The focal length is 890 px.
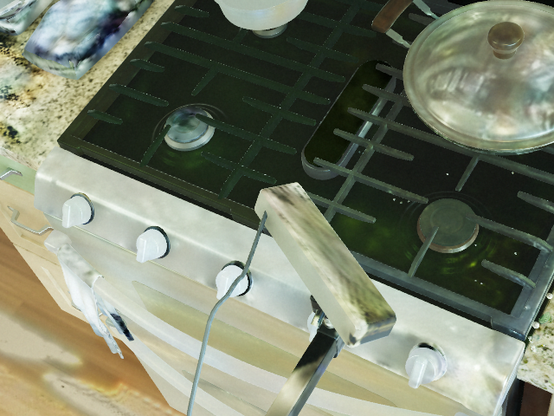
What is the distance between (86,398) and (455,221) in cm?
126.8

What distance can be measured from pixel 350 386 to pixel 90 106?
0.592 meters

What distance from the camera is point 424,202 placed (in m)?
1.200

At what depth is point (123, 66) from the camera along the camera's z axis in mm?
1449

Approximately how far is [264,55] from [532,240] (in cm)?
51.4

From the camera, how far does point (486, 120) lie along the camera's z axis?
1.154 m

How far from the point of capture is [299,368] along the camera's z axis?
2.735 feet

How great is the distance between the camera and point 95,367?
7.252 ft

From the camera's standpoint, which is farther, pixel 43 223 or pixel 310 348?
pixel 43 223

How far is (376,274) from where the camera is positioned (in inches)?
46.05

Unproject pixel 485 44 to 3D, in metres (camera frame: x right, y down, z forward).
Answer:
(0.280, -0.219, 1.203)

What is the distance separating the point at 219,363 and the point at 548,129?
539 millimetres

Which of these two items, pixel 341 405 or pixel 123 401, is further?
pixel 123 401

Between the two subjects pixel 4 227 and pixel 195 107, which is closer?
pixel 195 107

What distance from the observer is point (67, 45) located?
4.885 ft

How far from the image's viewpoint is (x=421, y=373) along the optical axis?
107.1cm

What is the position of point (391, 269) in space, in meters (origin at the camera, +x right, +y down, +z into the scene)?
(0.148, 0.080, 1.157)

